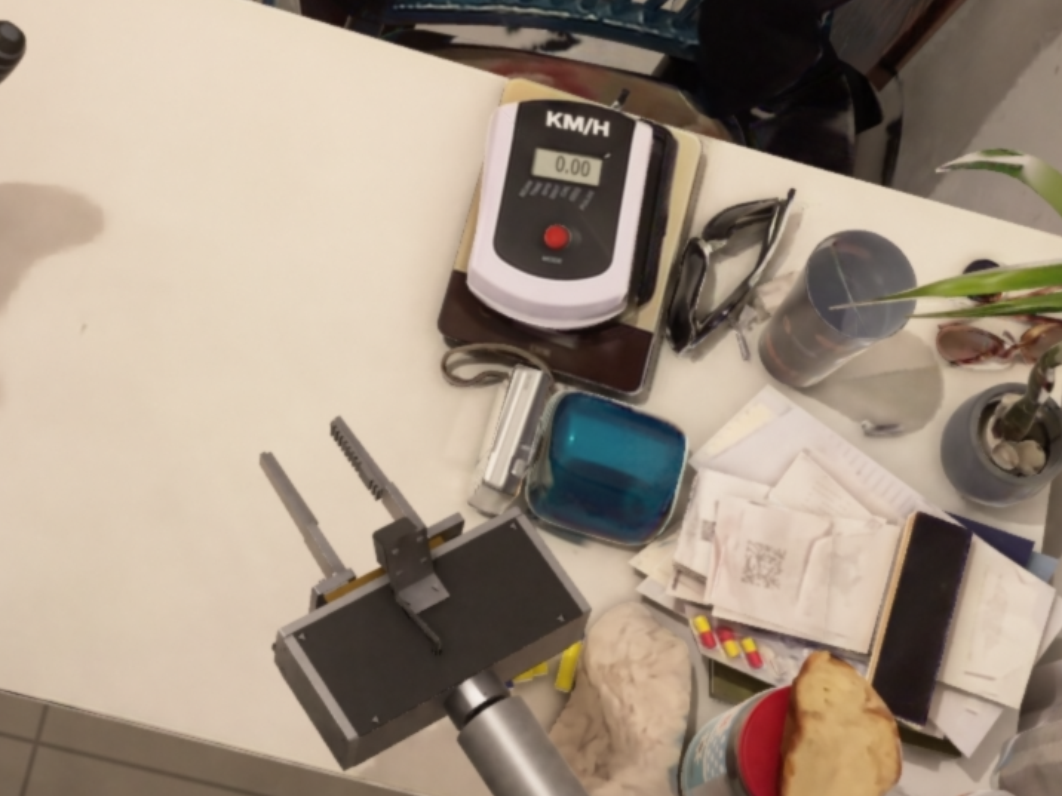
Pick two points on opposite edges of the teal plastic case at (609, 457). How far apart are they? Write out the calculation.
True size: about 9.2 cm
Edge pixels: (587, 535), (625, 403)
Size in pixels = sqrt((625 - 587)^2 + (535 - 403)^2) = 137 px
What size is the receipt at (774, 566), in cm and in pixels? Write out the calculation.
True size: about 8.1 cm
Edge pixels: (712, 552), (828, 578)
Size in pixels = sqrt((828 - 712)^2 + (578 - 552)^2) = 119 px
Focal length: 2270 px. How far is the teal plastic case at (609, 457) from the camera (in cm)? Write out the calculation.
Depth = focal length * true size / size in pixels = 2270 * 9.2 / 137 = 152.4 cm
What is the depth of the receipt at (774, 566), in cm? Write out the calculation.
Depth = focal length * true size / size in pixels = 2270 * 8.1 / 119 = 154.5 cm
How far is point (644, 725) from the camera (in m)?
1.470
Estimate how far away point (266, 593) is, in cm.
148.1
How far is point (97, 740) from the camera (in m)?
2.203
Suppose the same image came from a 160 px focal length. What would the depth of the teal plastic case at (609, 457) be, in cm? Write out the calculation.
Depth = focal length * true size / size in pixels = 160 * 9.2 / 137 = 10.7 cm
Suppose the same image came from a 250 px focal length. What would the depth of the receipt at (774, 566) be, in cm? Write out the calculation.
Depth = focal length * true size / size in pixels = 250 * 8.1 / 119 = 17.0 cm
